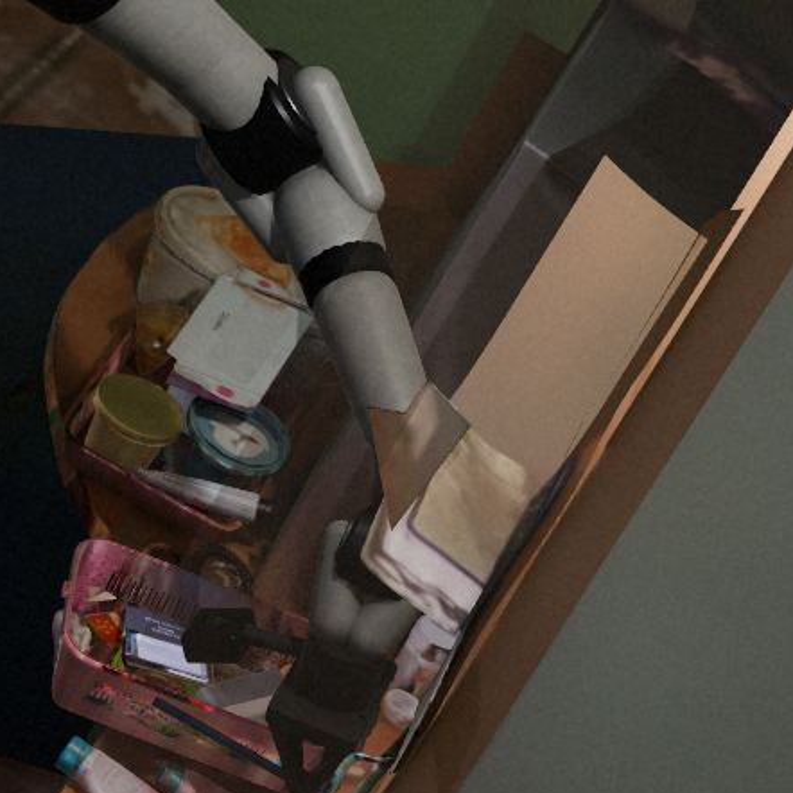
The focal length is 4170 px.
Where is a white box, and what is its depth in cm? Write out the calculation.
Pixel: (228, 322)
Edges: (191, 313), (279, 371)
Size in the image = √((279 − 191)² + (371 − 313)²) = 105 px
Physical size ≈ 8.3 cm
Distance = focal length × physical size ÷ size in the image = 4170 × 8.3 ÷ 105 = 329.6 cm
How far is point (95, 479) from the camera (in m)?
3.222
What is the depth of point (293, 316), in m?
3.368
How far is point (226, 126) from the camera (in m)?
2.891
